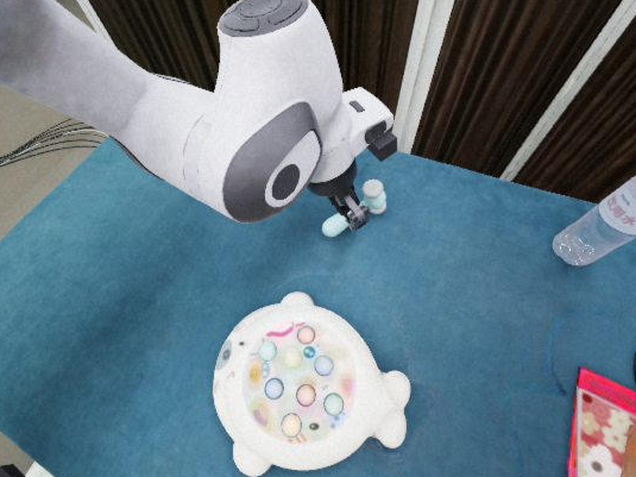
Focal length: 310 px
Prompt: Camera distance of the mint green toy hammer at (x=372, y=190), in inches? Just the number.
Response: 20.0

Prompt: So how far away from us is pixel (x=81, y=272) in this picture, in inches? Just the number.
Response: 21.5

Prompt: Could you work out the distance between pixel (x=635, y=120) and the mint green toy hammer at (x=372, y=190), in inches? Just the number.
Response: 33.3

